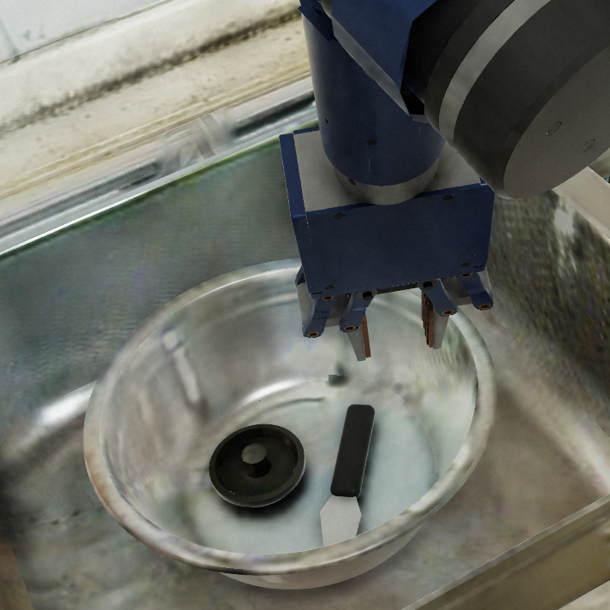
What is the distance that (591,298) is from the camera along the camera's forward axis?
2.244ft

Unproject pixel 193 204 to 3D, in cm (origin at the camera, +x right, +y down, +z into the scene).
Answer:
(-7.4, -6.7, 76.3)

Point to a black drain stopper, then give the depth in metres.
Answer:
(279, 465), 0.738 metres

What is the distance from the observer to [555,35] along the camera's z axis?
26.2 centimetres

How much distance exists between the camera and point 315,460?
746 millimetres

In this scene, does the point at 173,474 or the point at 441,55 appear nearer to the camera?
the point at 441,55

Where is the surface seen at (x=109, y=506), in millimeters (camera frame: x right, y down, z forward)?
(-109, 112, 636)

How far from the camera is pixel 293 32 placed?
0.841 meters

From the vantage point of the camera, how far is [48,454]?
2.568ft

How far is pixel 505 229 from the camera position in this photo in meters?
0.754

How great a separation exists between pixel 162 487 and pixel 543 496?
0.237 m

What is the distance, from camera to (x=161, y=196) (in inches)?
29.44

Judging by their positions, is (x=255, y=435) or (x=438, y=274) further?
(x=255, y=435)

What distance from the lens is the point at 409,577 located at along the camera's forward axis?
2.218ft

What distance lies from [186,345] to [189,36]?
0.762ft

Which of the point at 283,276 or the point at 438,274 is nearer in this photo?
the point at 438,274

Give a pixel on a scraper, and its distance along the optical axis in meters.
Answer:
(356, 430), 0.742 meters

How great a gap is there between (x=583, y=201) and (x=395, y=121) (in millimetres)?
307

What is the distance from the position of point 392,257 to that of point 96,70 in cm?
39.4
